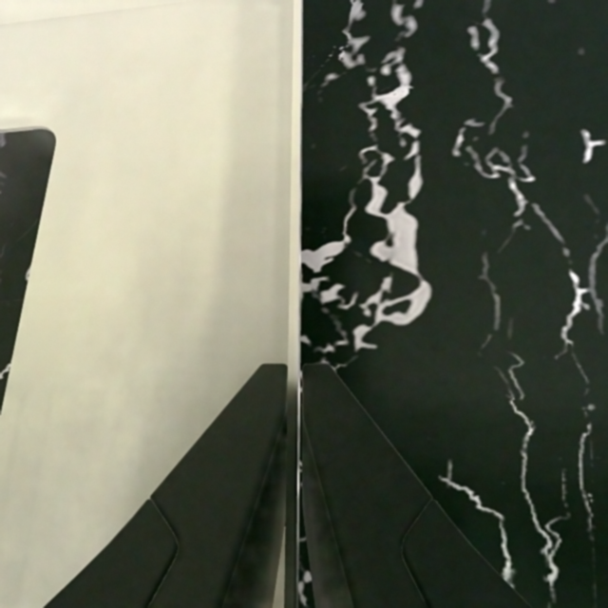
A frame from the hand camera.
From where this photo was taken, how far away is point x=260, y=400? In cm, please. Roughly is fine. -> ~8 centimeters.
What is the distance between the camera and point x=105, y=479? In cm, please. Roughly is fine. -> ~14 centimeters.
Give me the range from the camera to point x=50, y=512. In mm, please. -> ~140 millimeters.
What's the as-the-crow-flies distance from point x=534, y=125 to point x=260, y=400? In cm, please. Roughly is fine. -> ~22 centimeters.
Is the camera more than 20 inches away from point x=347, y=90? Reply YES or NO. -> NO.
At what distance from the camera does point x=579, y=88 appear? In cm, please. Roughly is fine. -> ~26 centimeters.
